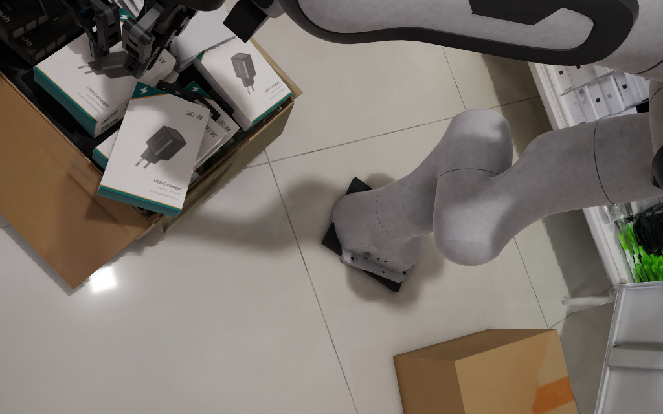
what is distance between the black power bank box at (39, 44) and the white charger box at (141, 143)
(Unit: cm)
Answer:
Just about 20 cm.
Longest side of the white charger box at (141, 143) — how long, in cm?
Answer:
Around 17 cm, longest side.
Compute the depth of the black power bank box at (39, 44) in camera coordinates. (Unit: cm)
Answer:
Around 64 cm.
